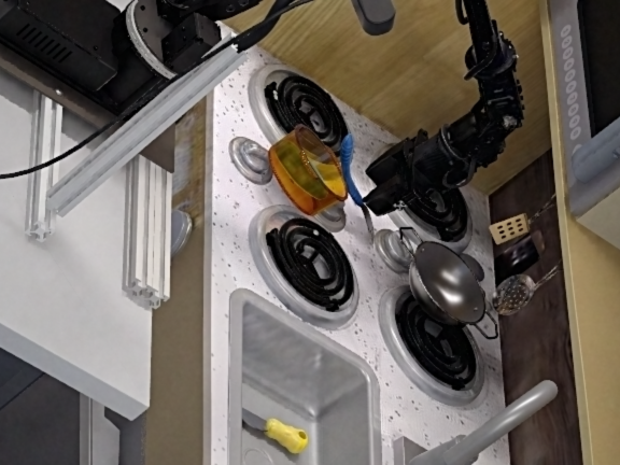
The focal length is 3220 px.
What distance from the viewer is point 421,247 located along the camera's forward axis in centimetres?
317.6

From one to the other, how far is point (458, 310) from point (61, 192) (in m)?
0.538

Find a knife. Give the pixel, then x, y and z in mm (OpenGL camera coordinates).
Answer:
(284, 436), at (-24, -191, -3018)

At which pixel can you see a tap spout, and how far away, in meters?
[494,427], 2.840 meters

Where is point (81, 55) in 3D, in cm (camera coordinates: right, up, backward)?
(-20.7, 16.0, -292.0)

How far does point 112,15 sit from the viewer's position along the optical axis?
9.782 feet

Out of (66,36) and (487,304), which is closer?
(66,36)

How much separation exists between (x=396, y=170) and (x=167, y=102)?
0.480m

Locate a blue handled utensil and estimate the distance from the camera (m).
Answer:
(346,154), 3.135 m

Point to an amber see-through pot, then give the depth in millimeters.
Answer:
(303, 140), 3154 millimeters

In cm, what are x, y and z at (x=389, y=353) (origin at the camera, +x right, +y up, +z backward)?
(7.7, -11.7, -311.9)

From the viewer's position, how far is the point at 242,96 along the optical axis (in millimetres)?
3194

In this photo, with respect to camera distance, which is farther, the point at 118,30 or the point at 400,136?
the point at 400,136

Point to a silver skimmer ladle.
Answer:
(509, 293)

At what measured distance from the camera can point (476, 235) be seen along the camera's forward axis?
3360 mm

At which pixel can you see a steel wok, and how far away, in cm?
(439, 282), 320.9 cm

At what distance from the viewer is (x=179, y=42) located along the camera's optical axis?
9.579 feet

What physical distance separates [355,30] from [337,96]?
3.58 inches

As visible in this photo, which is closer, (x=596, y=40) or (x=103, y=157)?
(x=103, y=157)

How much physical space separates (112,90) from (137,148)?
0.628 feet

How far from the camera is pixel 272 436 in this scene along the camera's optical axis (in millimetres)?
3016

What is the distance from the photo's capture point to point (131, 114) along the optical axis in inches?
117.10

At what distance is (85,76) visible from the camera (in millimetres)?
2939
